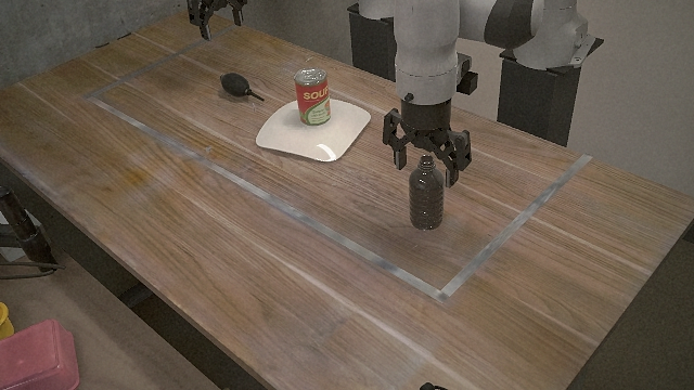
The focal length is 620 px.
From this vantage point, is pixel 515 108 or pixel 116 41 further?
pixel 116 41

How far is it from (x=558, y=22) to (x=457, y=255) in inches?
26.65

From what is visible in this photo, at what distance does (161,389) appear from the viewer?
103.8 centimetres

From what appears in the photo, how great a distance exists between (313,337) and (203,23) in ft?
2.591

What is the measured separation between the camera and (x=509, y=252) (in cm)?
101.9

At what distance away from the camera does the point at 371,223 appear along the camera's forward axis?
1.097 meters

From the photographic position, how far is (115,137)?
1.374 metres

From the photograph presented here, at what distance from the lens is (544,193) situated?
112.4 cm

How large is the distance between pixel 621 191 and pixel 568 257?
20.5 centimetres

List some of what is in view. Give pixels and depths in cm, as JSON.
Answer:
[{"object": "soup can", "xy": [316, 103], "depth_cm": 125.8}, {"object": "white plate", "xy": [287, 129], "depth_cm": 129.8}, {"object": "plastic bottle", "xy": [425, 194], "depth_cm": 101.1}]

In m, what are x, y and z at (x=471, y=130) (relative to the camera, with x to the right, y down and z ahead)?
(0.257, -0.133, 1.292)

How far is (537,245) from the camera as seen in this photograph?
40.44 inches

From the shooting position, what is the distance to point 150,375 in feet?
3.481

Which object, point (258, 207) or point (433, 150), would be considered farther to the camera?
point (258, 207)

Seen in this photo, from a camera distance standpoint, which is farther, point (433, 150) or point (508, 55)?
point (508, 55)

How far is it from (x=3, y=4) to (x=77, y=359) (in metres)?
0.931

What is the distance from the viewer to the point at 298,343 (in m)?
0.911

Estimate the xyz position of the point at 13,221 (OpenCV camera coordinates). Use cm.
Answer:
(-62.3, 5.0, 116.7)
